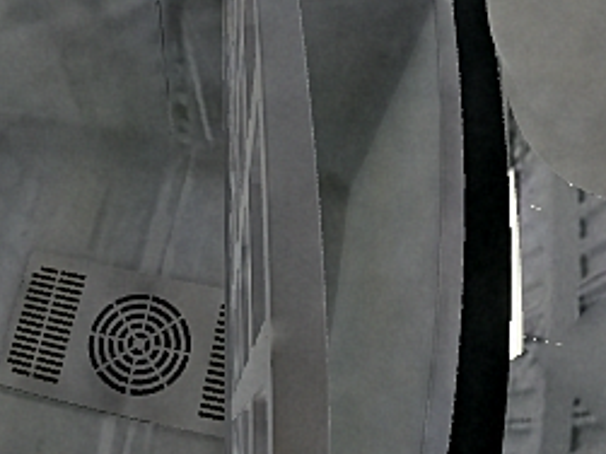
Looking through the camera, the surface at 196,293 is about 40.2 cm away.
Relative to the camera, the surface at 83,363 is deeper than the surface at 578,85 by 24.0 cm.
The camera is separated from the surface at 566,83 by 12.9 cm.
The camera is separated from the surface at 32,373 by 35.2 cm.
